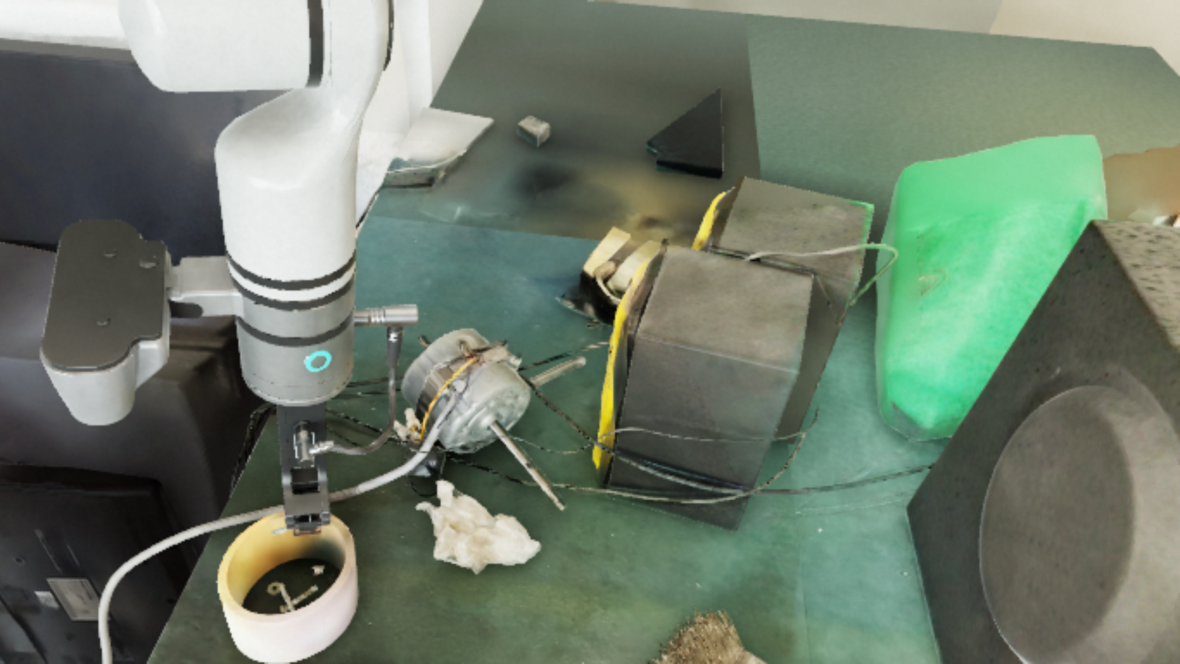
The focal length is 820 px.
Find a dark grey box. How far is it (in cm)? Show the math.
Pixel: (731, 223)
Edges: (708, 211), (867, 242)
Apparent size = sqrt((867 - 708)^2 + (242 - 211)^2) = 162 px
Actual size ≈ 11.6 cm
Depth = focal length * actual size / apparent size = 820 * 11.6 / 162 = 58.7 cm
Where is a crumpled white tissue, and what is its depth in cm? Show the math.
Pixel: (475, 540)
Edges: (416, 506), (518, 561)
Apparent size = sqrt((518 - 416)^2 + (561 - 506)^2) = 116 px
Actual size ≈ 8.4 cm
Depth = focal length * actual size / apparent size = 820 * 8.4 / 116 = 59.4 cm
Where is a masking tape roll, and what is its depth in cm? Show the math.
Pixel: (291, 630)
Edges: (218, 587), (357, 587)
Apparent size = 357 - 218 = 139 px
Actual size ≈ 8.7 cm
Depth = focal length * actual size / apparent size = 820 * 8.7 / 139 = 51.3 cm
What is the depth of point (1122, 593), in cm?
37.2
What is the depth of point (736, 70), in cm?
119.3
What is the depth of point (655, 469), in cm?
59.7
